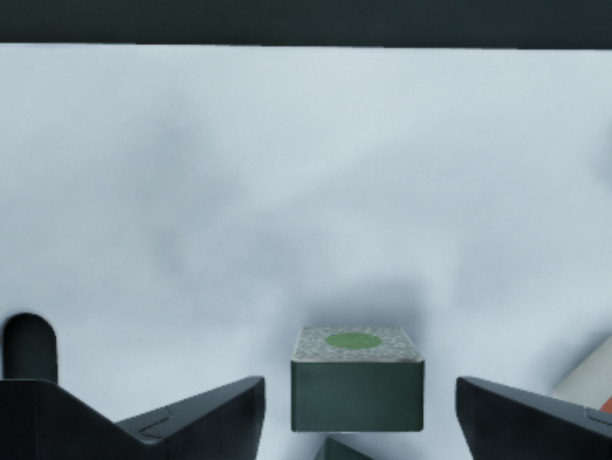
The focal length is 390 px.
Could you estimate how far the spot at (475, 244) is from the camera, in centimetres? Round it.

It's 14 cm away.

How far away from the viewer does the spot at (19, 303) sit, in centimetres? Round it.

The spot at (19, 303) sits about 15 cm away.

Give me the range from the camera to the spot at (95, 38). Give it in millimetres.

Roughly 155 mm.

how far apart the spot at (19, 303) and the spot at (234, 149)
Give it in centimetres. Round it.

~10 cm

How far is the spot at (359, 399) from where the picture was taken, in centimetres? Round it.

Roughly 10 cm from the viewpoint.

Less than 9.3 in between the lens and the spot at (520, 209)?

yes

